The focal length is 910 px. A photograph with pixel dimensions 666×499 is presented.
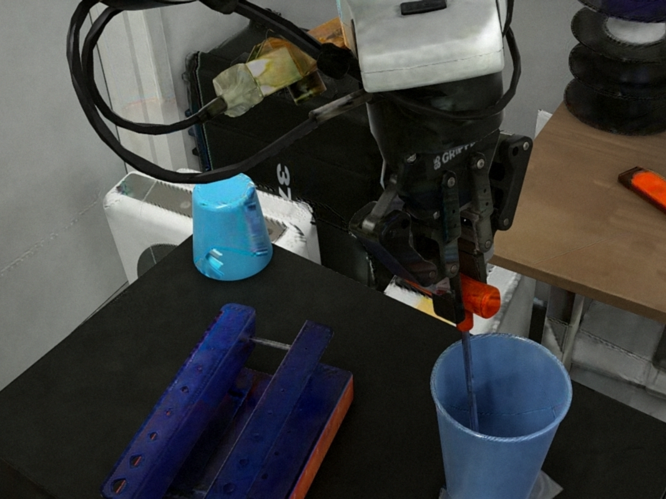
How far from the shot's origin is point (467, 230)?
54.6cm

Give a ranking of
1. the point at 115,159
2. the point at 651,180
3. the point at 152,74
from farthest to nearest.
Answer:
1. the point at 115,159
2. the point at 152,74
3. the point at 651,180

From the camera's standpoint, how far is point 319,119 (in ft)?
1.45

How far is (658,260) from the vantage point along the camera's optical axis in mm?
1219

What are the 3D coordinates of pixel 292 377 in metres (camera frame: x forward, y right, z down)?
(0.663, -0.030, 0.093)

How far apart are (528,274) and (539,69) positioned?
0.69m

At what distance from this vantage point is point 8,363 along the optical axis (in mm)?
1991

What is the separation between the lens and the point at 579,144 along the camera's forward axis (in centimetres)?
142.5

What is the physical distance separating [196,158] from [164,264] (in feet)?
4.18

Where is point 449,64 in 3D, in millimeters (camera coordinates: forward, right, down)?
(397, 51, -81)

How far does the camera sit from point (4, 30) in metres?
1.69

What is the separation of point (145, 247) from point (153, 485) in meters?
1.26

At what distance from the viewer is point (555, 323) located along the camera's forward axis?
5.742ft

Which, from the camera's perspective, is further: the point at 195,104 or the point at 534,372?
the point at 195,104

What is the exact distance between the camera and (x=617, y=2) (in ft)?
4.37

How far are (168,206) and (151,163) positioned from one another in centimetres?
139.7

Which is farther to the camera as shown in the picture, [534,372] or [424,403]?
[424,403]
